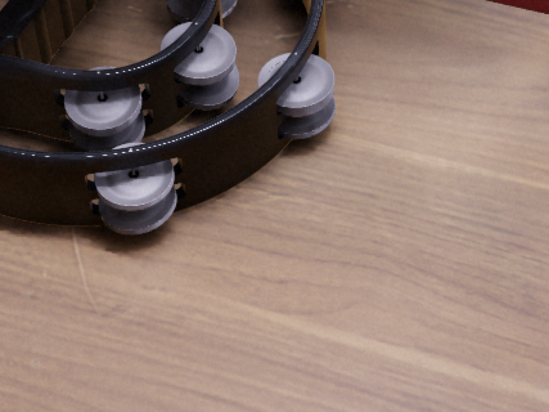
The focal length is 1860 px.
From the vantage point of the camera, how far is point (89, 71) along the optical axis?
2.783ft

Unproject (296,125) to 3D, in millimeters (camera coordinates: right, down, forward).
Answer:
(10, -38, 870)

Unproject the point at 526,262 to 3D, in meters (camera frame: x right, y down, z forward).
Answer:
(0.112, 0.025, 0.832)

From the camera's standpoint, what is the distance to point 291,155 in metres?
0.876

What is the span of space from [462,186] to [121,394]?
7.41 inches

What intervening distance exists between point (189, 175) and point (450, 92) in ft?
0.466

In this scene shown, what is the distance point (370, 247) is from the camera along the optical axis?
840mm

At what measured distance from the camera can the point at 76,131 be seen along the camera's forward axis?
87.3cm

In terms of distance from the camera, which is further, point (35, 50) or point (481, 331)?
point (35, 50)

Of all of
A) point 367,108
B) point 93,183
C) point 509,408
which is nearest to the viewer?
point 509,408

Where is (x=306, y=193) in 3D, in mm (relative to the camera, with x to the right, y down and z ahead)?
(15, -6, 861)

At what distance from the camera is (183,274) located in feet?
2.737

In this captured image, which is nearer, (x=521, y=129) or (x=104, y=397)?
(x=104, y=397)

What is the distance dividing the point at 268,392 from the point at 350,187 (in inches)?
4.64

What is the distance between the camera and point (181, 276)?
83.4 cm

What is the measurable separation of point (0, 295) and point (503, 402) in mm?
227

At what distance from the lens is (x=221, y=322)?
0.817 m

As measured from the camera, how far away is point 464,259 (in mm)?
834

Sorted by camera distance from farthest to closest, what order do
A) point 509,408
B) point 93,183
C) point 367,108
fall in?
1. point 367,108
2. point 93,183
3. point 509,408

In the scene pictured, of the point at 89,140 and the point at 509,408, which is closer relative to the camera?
the point at 509,408

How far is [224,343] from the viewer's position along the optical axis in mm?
810

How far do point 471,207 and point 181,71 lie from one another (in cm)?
14.9

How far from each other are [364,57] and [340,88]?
24 mm
